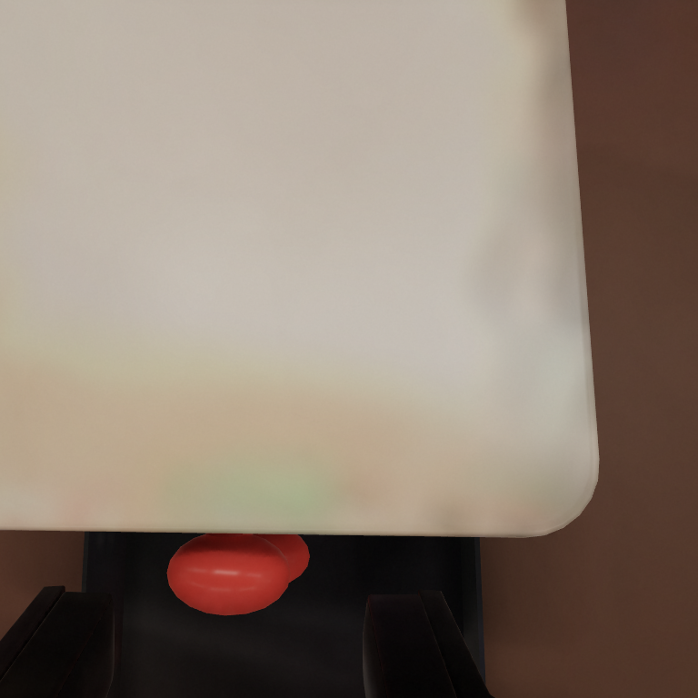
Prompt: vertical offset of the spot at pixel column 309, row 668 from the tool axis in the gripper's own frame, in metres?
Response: Down 0.061 m

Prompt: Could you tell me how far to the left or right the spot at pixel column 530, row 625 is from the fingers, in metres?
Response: Right 0.095 m

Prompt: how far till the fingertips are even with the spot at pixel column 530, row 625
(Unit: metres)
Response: ~0.098 m

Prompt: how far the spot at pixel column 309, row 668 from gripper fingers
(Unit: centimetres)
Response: ~11.1 cm

